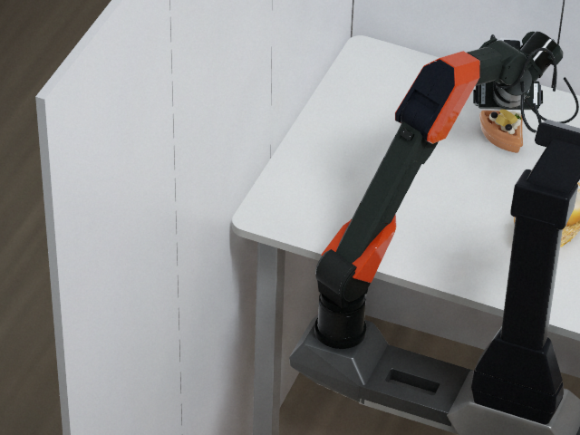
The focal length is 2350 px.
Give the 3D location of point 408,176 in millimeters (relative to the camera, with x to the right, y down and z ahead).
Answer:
(198, -69, 3945)

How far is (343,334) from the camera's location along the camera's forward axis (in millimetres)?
4043

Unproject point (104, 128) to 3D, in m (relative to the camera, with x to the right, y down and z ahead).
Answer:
(-0.271, -0.131, 3.445)

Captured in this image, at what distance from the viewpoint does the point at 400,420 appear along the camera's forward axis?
4.803 meters

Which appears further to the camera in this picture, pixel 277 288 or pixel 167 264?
pixel 277 288

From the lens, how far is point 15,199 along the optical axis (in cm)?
526.0

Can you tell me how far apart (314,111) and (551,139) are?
792 millimetres

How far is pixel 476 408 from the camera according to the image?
395.7cm

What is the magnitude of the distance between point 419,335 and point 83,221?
163.6cm

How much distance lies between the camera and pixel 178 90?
3698mm

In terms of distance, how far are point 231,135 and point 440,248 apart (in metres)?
0.420

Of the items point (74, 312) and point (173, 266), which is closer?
point (74, 312)

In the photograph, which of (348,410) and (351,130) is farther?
(348,410)

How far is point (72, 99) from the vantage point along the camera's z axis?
3.296 m

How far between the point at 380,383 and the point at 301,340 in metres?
0.165

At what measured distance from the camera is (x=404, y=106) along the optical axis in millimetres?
3934

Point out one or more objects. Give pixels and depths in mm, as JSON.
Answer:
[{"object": "brown toy dessert", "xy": [510, 123], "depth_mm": 4287}]

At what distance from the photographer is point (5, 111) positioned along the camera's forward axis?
17.984 ft
